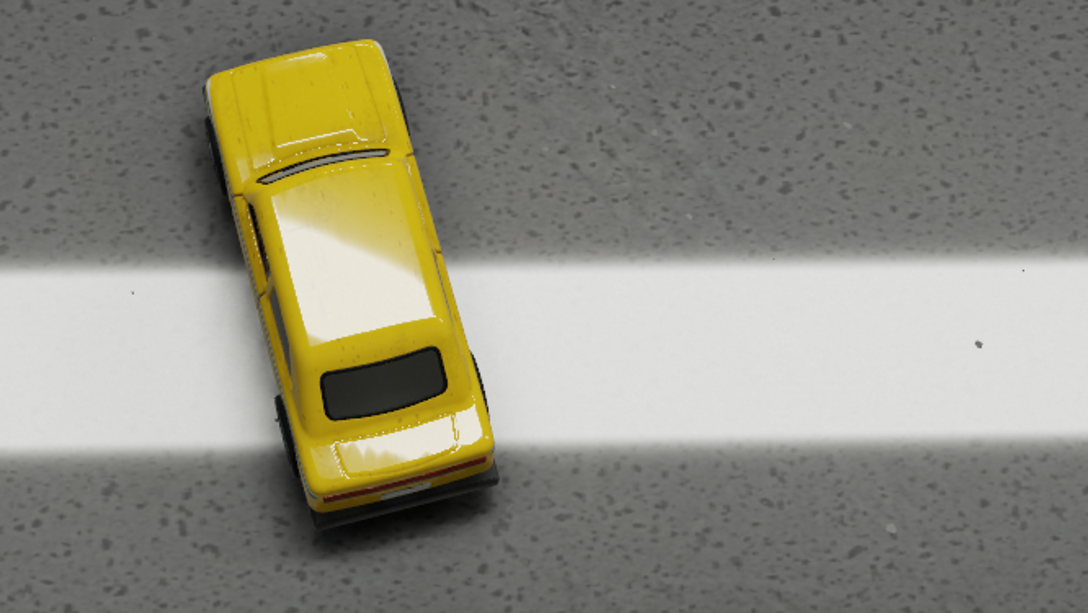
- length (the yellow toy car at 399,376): 10 centimeters
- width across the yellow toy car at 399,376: 4 centimeters
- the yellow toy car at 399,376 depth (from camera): 52 centimeters
